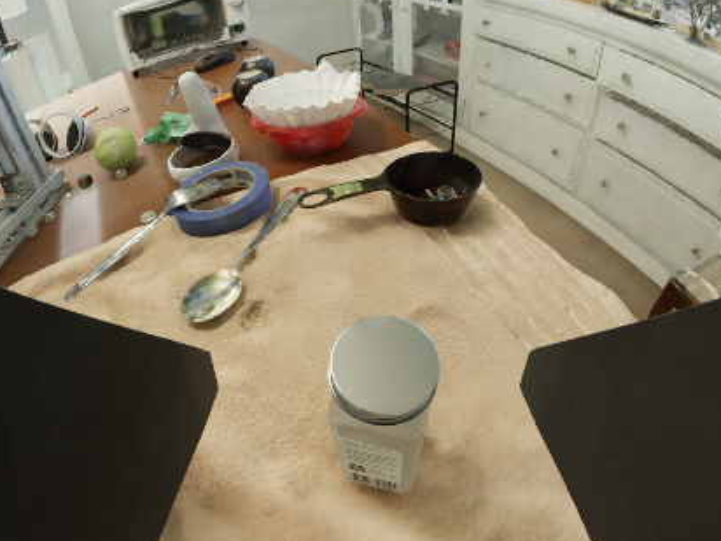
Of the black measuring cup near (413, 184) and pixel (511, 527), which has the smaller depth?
pixel (511, 527)
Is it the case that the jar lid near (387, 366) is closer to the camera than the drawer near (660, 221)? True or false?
true
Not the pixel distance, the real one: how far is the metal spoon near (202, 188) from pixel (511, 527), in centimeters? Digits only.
40
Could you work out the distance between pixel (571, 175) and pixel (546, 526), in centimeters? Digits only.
166
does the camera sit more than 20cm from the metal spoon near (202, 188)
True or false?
true
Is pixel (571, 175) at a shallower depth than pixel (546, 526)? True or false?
false
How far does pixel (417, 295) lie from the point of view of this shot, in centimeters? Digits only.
31
